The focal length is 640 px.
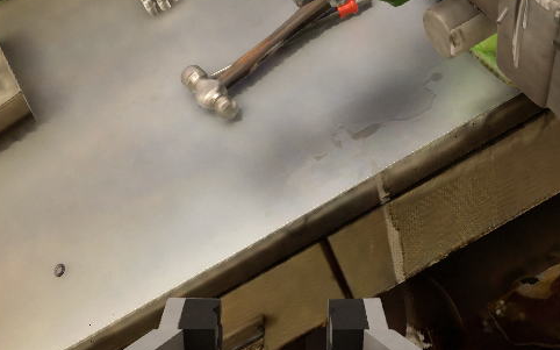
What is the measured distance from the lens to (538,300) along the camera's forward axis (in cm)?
114.3

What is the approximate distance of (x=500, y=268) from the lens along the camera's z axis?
4.419 ft

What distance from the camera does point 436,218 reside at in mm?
681

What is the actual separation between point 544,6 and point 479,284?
1.14 m

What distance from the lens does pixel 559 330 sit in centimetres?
111.7

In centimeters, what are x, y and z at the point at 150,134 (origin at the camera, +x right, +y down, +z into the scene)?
(-14.7, -4.6, 72.8)

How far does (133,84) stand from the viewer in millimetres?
794

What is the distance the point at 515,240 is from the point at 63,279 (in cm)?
103.2

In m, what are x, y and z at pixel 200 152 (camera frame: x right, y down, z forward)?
(-0.085, -0.024, 0.685)

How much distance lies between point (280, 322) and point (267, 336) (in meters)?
0.02

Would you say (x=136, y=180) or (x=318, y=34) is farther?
(x=318, y=34)

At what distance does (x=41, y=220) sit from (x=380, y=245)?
367 millimetres

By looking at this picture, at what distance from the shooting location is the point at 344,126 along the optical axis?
2.115 ft

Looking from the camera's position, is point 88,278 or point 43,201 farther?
point 43,201

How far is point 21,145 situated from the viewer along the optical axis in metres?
0.79

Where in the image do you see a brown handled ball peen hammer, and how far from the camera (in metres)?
(310,12), 0.725 metres

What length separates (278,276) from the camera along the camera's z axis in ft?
2.09

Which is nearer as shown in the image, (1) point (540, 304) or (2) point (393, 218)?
(2) point (393, 218)
